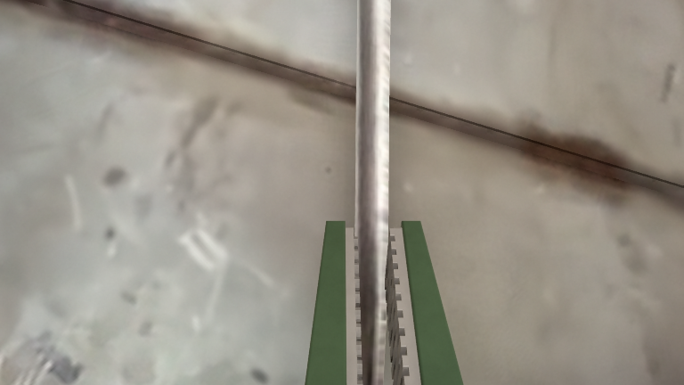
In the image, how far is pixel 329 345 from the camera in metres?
0.095

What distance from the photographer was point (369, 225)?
132 millimetres

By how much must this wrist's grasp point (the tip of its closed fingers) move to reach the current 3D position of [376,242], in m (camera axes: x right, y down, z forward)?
(0.001, -0.004, 0.006)

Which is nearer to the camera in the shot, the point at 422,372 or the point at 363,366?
the point at 422,372

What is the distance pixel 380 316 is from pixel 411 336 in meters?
0.034

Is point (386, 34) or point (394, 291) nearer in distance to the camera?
point (394, 291)

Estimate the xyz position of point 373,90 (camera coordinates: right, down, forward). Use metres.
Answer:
(0.009, -0.027, 0.133)

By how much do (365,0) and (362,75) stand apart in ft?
0.066

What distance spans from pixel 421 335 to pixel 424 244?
0.079 ft

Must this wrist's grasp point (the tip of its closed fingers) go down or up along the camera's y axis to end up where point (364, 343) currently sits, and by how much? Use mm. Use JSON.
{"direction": "down", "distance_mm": 22}

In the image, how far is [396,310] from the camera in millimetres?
104

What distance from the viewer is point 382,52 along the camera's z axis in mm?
133

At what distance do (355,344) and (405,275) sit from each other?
0.067 feet

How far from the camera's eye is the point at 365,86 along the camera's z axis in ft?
0.437

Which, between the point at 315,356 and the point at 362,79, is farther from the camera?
the point at 362,79

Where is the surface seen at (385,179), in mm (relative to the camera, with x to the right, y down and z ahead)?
(12, -4, 134)

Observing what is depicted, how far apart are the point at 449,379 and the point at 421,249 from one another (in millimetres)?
31

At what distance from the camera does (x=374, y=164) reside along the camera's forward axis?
13.2 centimetres

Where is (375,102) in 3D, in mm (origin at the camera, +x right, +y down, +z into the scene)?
(9, -24, 133)

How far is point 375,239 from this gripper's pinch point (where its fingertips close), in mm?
8

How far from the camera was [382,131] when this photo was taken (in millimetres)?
133

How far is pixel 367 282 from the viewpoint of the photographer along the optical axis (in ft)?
0.431

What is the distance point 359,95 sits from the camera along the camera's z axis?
0.135m

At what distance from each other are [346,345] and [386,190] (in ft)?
0.162
